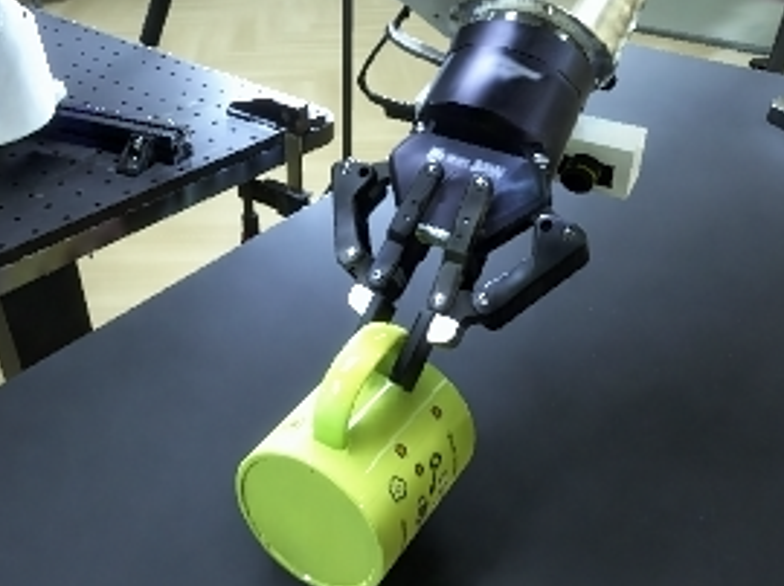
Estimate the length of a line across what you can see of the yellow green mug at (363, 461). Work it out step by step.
Actual size ≈ 12.4 cm
Opposite edges: (277, 559), (441, 374)
Apparent size = √((441 - 277)² + (559 - 374)²) = 247 px
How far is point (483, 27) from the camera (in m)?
0.367
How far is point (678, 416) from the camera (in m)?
0.480
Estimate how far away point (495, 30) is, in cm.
36.2
